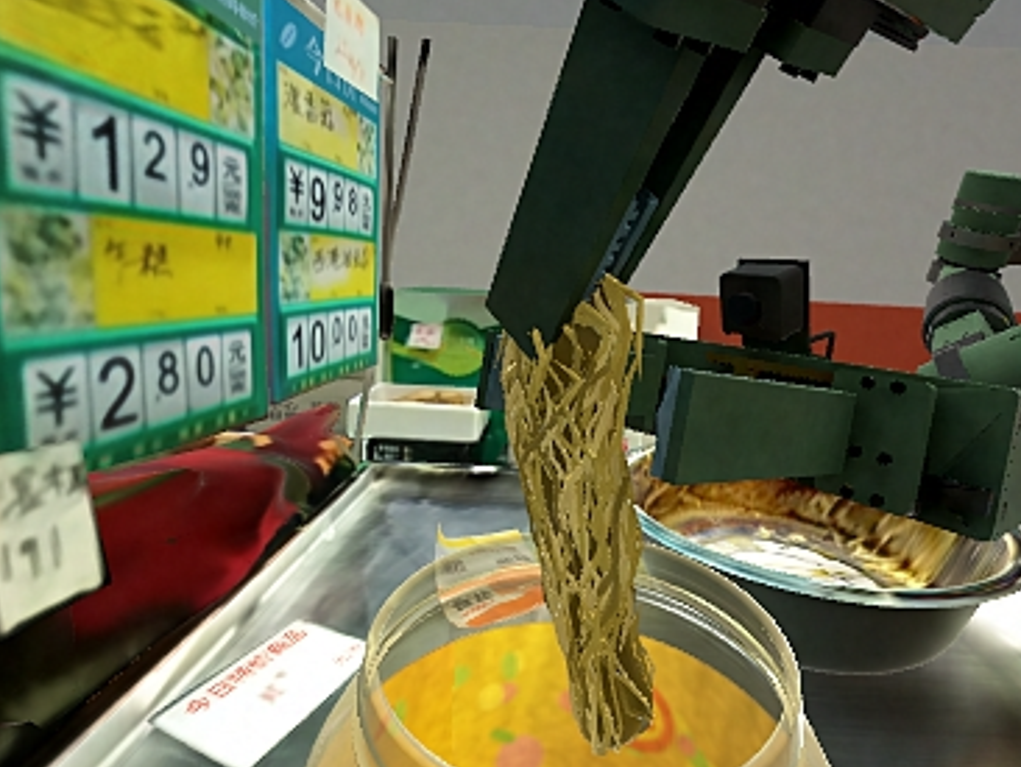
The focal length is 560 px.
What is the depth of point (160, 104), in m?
0.362
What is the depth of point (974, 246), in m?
0.543
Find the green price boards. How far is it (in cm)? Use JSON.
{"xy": [157, 165], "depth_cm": 36.2}
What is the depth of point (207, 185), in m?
0.407
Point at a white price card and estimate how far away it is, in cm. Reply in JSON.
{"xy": [246, 707], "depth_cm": 41.3}
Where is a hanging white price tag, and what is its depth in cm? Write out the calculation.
Position in the image: (23, 542)
Endpoints: (21, 449), (53, 613)
Apparent size = √((53 - 21)² + (613 - 449)²) = 167 px
Actual size ≈ 8.6 cm
Distance = focal length × actual size / apparent size = 560 × 8.6 / 167 = 28.8 cm
